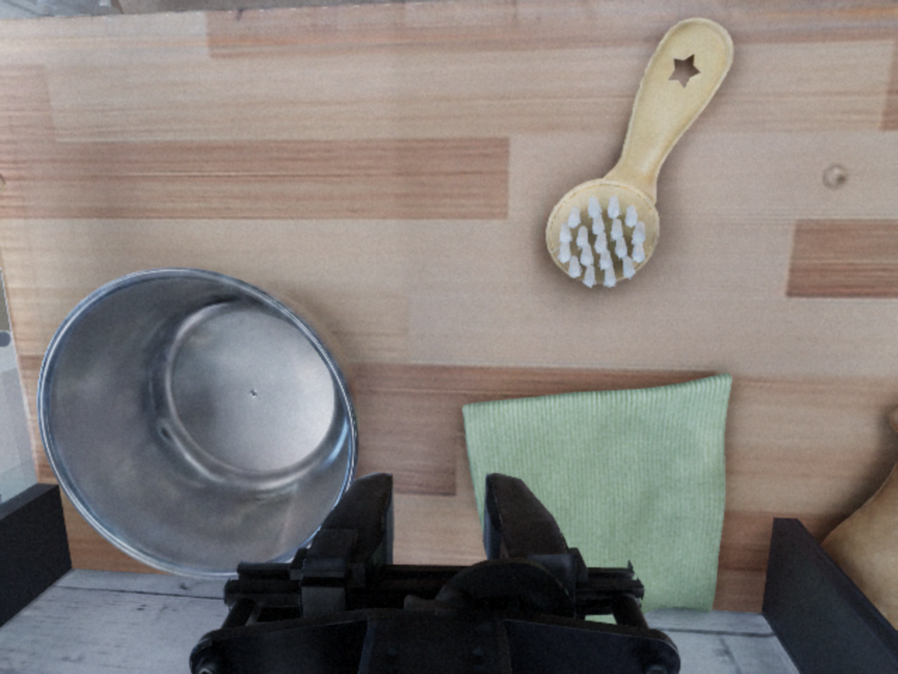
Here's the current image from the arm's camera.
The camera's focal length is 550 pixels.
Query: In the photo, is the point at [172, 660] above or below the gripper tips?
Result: below
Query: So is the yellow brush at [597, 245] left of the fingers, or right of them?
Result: right
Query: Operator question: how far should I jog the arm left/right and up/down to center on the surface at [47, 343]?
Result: 175 mm left and 36 mm up
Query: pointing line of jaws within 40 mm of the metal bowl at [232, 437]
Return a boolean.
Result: false
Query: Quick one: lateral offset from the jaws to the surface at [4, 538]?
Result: 183 mm left
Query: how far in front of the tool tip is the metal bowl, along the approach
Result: 69 mm
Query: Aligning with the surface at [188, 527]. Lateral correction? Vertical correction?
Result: 104 mm left and 34 mm down
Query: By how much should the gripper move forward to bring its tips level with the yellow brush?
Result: 28 mm
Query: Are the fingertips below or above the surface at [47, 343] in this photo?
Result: below
